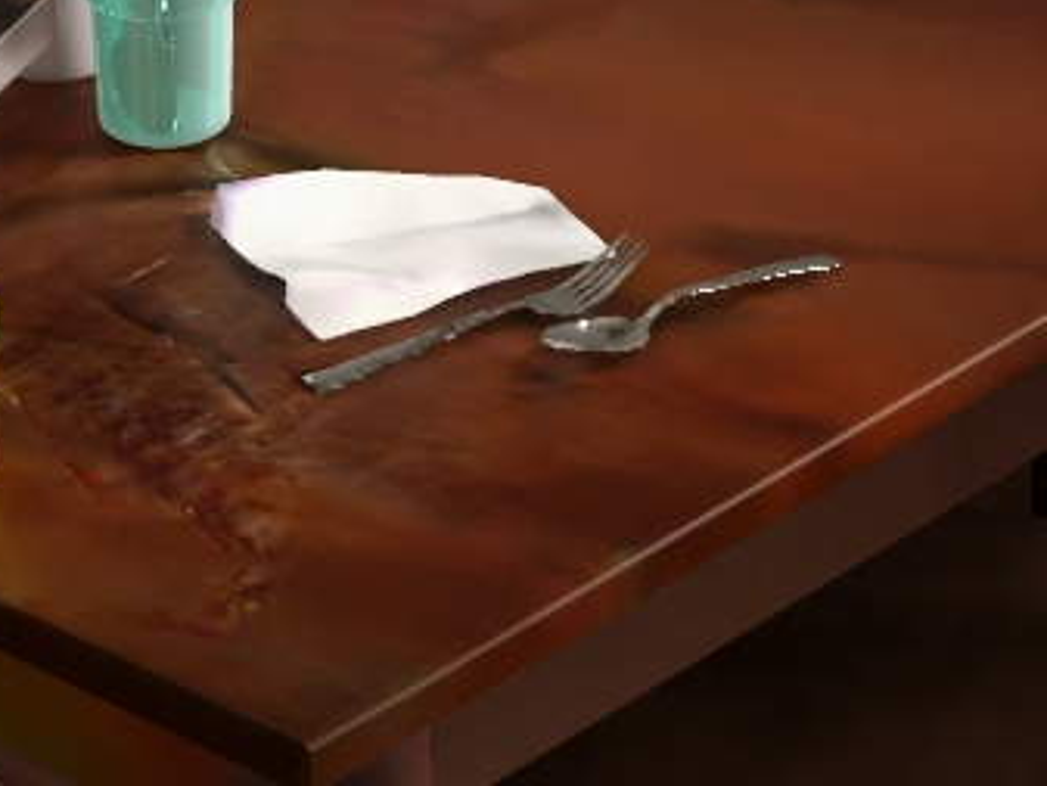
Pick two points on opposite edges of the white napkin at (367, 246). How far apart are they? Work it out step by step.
Physical size ~ 16.5 cm
Edge pixels: (254, 265), (571, 212)
Apparent size = sqrt((571 - 254)**2 + (265 - 212)**2) = 321 px
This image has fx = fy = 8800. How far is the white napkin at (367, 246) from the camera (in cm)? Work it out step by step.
Distance = focal length * physical size / apparent size = 8800 * 16.5 / 321 = 452.3 cm
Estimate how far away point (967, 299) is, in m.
4.294
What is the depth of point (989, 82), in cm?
448.9
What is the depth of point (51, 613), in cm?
407.8
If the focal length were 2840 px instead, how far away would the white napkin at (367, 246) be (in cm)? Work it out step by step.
Distance = focal length * physical size / apparent size = 2840 * 16.5 / 321 = 146.0 cm
